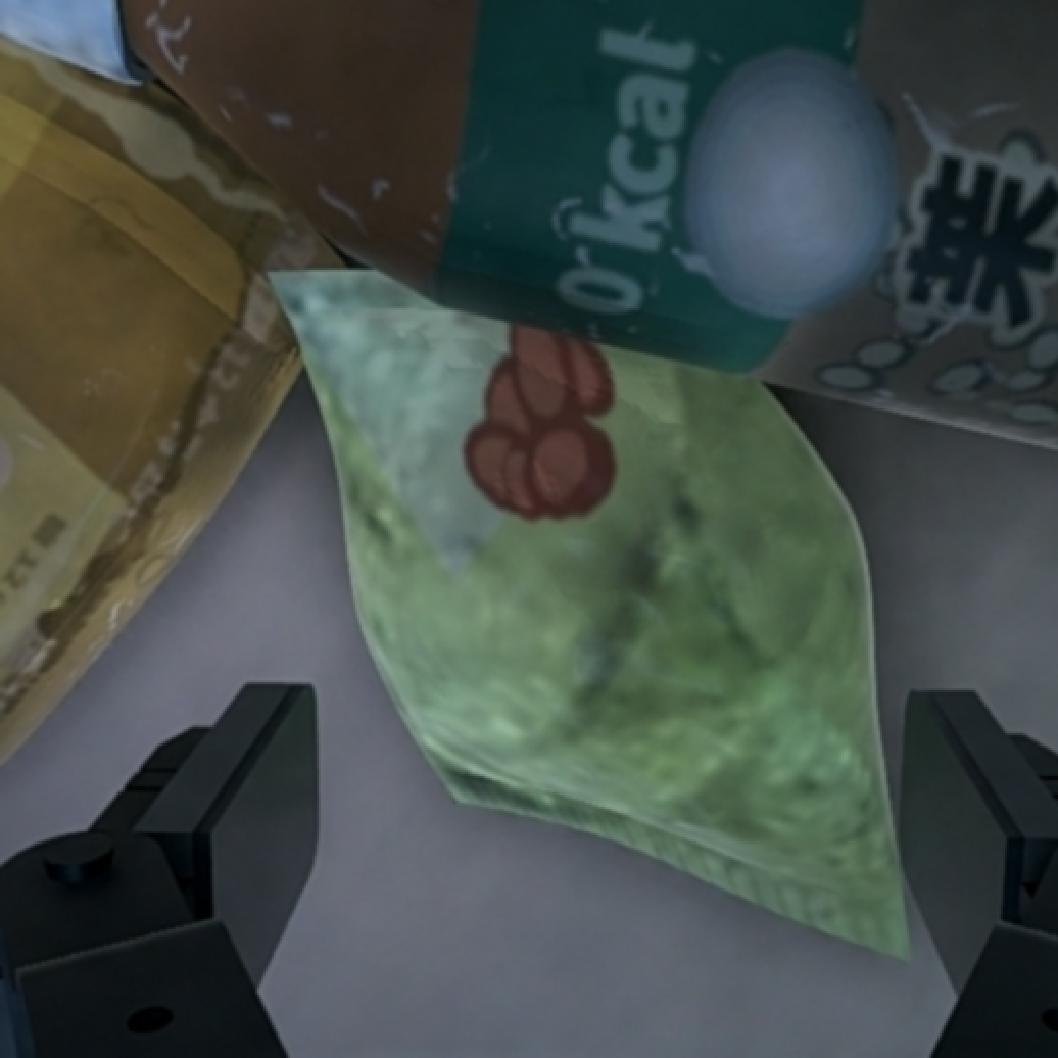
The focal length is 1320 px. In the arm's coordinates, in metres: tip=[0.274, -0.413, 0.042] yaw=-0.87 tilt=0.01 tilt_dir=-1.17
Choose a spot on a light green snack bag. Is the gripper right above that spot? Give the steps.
Light green snack bag: at (530, 527)
Spot straight below the gripper: (611, 709)
Offset right in the image ≈ -0.010 m
Offset up in the image ≈ 0.023 m
Image right, in the arm's axes = (cos(yaw), sin(yaw)) = (cos(-0.87), sin(-0.87)) = (0.645, -0.764)
Image up, in the arm's axes = (-sin(yaw), cos(yaw)) = (0.764, 0.645)
Move = offset right * image right + offset up * image up = -0.010 * (0.645, -0.764) + 0.023 * (0.764, 0.645) = (0.011, 0.022) m
Target = tip + move = (0.274, -0.413) + (0.011, 0.022) = (0.285, -0.391) m
Distance to move = sqrt(0.011^2 + 0.022^2) = 0.025 m
Lined up (within 0.02 m)? 0.025 >= 0.02, so no
